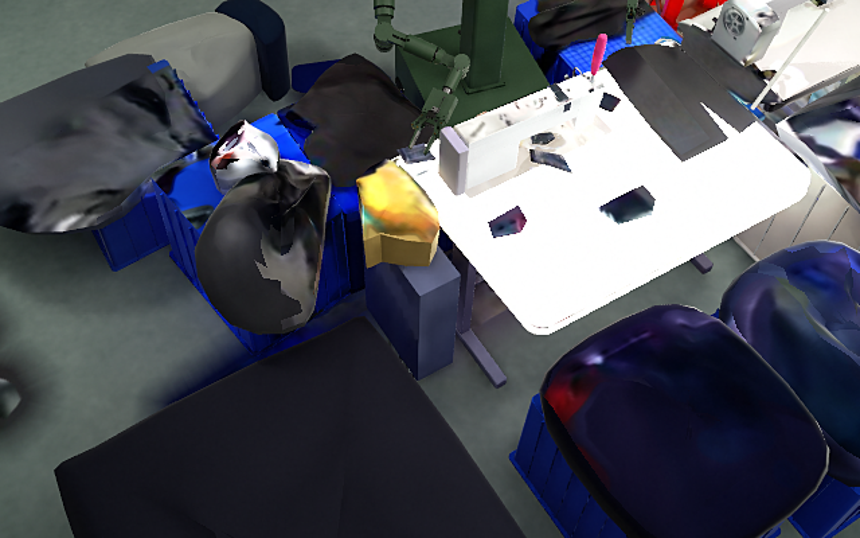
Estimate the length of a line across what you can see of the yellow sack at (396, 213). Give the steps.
Real size ~ 25.8 cm
Opposite edges: (360, 218), (436, 208)
Size in pixels = sqrt((436 - 360)**2 + (218 - 208)**2) = 77 px
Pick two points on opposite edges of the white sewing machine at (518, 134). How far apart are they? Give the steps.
Real size ~ 60.7 cm
Opposite edges: (438, 172), (601, 96)
Size in pixels = sqrt((601 - 438)**2 + (172 - 96)**2) = 180 px
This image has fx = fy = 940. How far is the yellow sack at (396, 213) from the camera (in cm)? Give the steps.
Depth = focal length * real size / size in pixels = 940 * 25.8 / 77 = 315.0 cm
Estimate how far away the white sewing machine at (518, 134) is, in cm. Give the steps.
Depth = focal length * real size / size in pixels = 940 * 60.7 / 180 = 317.0 cm
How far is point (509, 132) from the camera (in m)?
3.032
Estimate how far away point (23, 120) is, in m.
3.702
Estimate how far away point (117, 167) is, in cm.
355.9
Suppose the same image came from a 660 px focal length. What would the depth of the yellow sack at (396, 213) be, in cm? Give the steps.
Depth = focal length * real size / size in pixels = 660 * 25.8 / 77 = 221.1 cm
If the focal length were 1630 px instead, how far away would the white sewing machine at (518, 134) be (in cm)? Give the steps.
Depth = focal length * real size / size in pixels = 1630 * 60.7 / 180 = 549.7 cm
